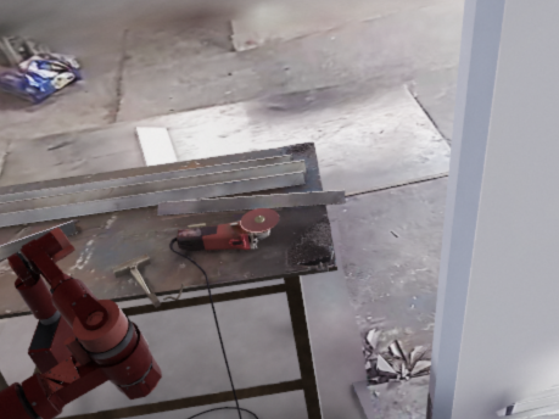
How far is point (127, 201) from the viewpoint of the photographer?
6.963 feet

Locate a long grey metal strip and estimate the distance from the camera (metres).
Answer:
(225,205), 2.039 metres

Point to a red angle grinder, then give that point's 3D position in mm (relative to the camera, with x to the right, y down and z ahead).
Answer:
(261,218), at (-49, 25, 1847)

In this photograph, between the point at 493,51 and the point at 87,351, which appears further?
the point at 87,351

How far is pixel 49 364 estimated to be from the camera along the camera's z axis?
1277 millimetres

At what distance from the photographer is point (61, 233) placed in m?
1.234

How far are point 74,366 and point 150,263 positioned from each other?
936mm

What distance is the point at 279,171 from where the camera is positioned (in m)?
2.143

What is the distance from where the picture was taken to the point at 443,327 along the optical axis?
1.244m

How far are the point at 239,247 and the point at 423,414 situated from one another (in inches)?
36.58

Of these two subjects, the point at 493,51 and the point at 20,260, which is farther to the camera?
the point at 20,260

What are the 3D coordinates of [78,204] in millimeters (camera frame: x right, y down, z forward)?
(-622, -17, 2134)

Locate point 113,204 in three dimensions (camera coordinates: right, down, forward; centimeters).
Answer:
(-51.1, -1.7, 212.3)

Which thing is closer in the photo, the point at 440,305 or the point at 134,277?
the point at 440,305

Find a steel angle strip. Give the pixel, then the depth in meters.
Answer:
[27,206], 2.172 meters

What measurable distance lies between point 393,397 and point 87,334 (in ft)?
5.469

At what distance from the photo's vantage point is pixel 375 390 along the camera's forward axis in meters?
2.385

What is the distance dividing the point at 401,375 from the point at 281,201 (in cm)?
85.3

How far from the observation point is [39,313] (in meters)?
1.270

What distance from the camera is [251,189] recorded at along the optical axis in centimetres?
210.1
